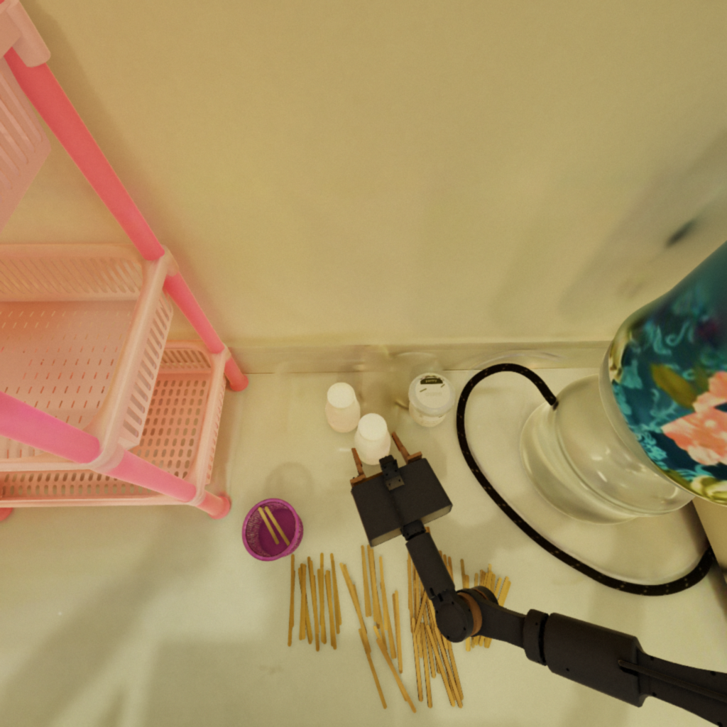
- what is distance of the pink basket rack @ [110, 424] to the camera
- Approximately 0.366m
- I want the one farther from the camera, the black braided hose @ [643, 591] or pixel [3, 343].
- The black braided hose @ [643, 591]
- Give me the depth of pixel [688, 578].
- Approximately 0.629m
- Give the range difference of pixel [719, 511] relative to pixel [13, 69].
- Approximately 0.341m
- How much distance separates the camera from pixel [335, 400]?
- Approximately 0.670m
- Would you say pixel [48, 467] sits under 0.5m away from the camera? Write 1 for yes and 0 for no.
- 1
